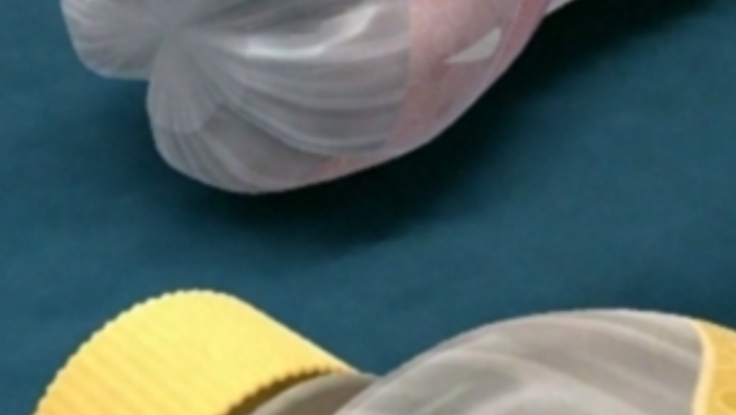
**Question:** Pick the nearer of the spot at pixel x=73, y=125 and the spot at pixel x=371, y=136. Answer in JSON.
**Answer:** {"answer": "spot at pixel x=371, y=136"}

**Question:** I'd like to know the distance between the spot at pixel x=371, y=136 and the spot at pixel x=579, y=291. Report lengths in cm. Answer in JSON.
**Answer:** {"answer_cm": 3.7}

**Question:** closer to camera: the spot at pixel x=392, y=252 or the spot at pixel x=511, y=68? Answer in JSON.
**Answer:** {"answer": "spot at pixel x=392, y=252"}

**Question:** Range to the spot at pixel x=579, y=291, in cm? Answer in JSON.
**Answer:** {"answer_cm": 23.6}

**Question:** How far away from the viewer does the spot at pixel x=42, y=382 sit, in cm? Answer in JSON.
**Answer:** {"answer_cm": 22.0}

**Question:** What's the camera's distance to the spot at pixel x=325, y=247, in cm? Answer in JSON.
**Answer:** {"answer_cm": 24.8}

